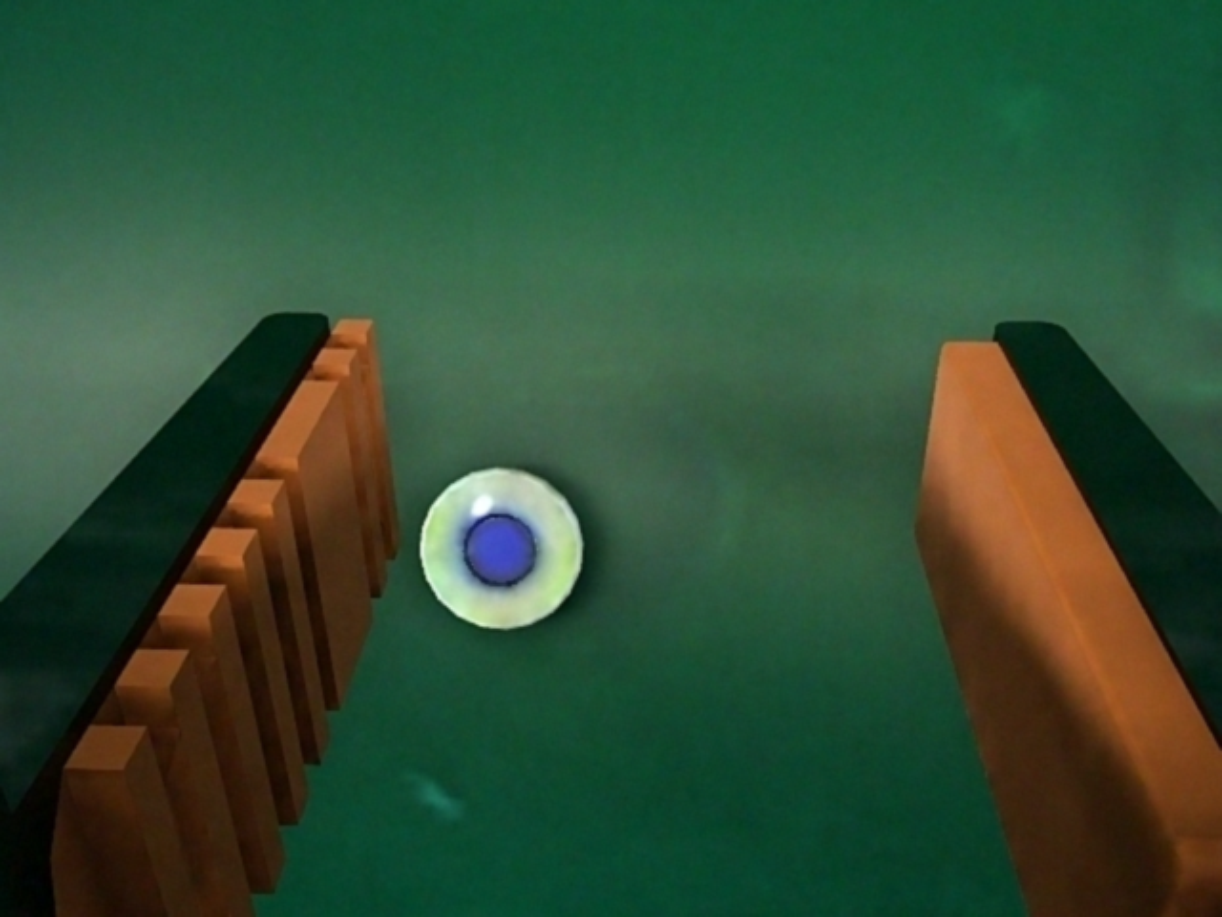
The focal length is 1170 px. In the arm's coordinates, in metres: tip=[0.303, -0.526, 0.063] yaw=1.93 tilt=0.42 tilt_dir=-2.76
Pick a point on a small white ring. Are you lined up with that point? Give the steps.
Small white ring: at (503, 579)
Where the gripper would land: (663, 399)
Offset right in the image: about -0.014 m
Offset up in the image: about -0.016 m
Image right, in the arm's axes = (cos(yaw), sin(yaw)) = (cos(1.93), sin(1.93)) = (-0.352, 0.936)
Image up, in the arm's axes = (-sin(yaw), cos(yaw)) = (-0.936, -0.352)
Move = offset right * image right + offset up * image up = -0.014 * (-0.352, 0.936) + (-0.016) * (-0.936, -0.352) = (0.020, -0.007) m
Goal = tip + move = (0.303, -0.526) + (0.020, -0.007) = (0.323, -0.533) m
Distance to move = sqrt(0.020^2 + (-0.007)^2) = 0.021 m
Lined up (within 0.02 m)? 0.021 >= 0.02, so no
